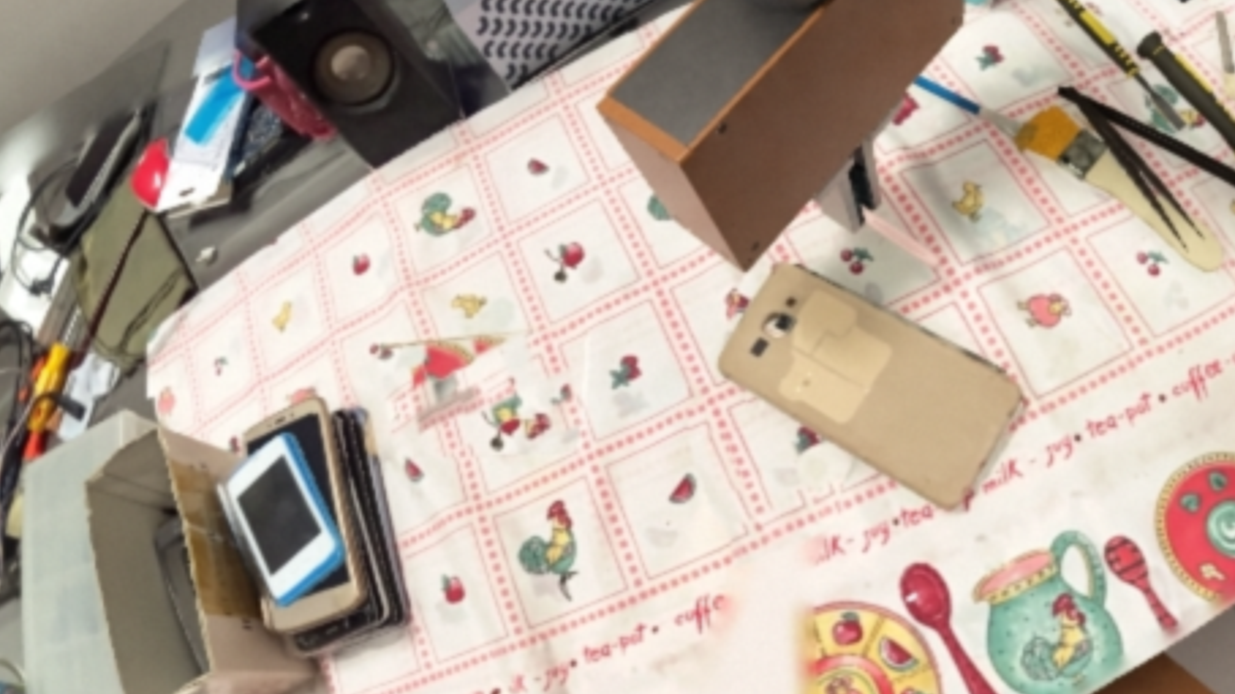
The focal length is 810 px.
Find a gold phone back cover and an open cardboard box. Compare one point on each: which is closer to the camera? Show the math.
Gold phone back cover: at (831, 355), depth ≈ 43.0 cm
Open cardboard box: at (153, 499), depth ≈ 50.9 cm
Compare the depths: 43.0 < 50.9
Closer: gold phone back cover
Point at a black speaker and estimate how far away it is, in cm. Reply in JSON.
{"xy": [325, 6], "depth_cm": 46.6}
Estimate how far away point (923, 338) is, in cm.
41.6
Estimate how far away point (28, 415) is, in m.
0.639
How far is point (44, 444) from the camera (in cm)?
61.9
